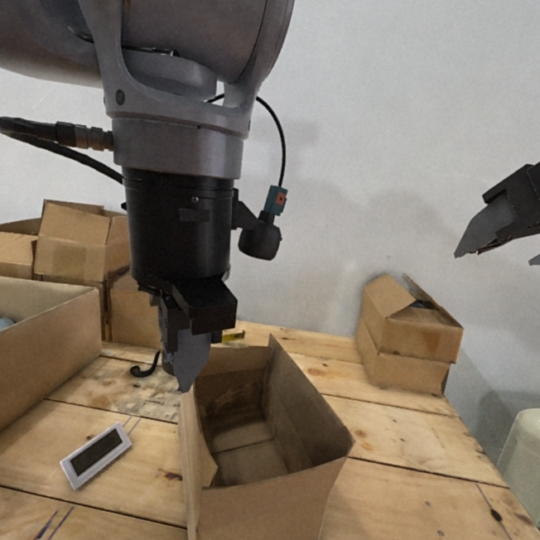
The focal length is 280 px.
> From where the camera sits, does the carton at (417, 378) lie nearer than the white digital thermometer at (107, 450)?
No
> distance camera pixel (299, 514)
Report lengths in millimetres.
Approx. 232 millimeters
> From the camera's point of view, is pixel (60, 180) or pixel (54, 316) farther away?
Pixel (60, 180)
